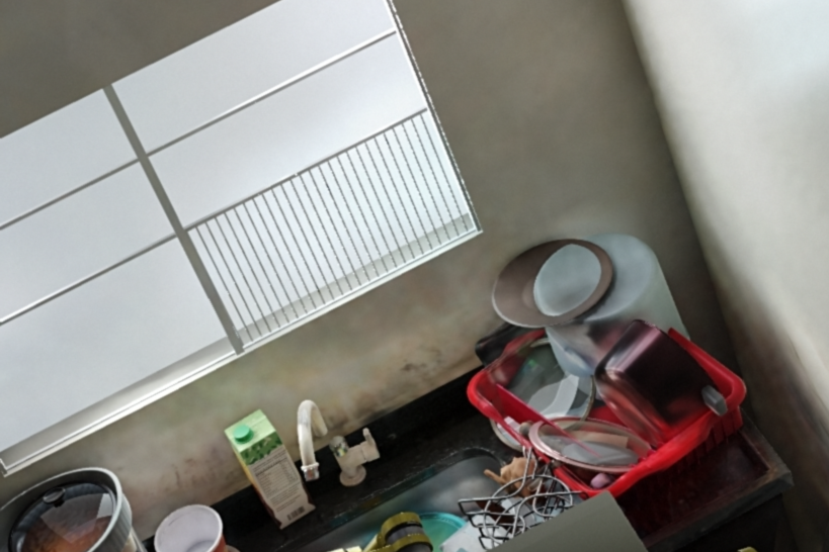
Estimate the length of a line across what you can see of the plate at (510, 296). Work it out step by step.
Actual size ≈ 22.0 cm
Opposite edges: (492, 303), (612, 263)
Apparent size = √((612 − 492)² + (303 − 263)²) = 126 px
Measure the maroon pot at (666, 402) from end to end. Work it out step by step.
Actual size ≈ 18.7 cm
Opposite edges: (613, 345), (692, 423)
Apparent size = √((692 − 613)² + (423 − 345)²) = 111 px
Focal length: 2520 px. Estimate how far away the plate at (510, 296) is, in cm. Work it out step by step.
Distance from the camera = focal length × actual size ÷ apparent size = 2520 × 22.0 ÷ 126 = 440.0 cm
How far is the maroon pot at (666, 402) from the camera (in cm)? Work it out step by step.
Distance from the camera = focal length × actual size ÷ apparent size = 2520 × 18.7 ÷ 111 = 424.5 cm
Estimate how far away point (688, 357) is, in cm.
418.0
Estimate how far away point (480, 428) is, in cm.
450.6
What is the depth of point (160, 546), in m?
4.396
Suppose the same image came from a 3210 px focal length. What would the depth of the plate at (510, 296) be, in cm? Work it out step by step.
Distance from the camera = focal length × actual size ÷ apparent size = 3210 × 22.0 ÷ 126 = 560.5 cm
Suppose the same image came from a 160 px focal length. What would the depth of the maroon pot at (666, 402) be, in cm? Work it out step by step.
Distance from the camera = focal length × actual size ÷ apparent size = 160 × 18.7 ÷ 111 = 27.0 cm
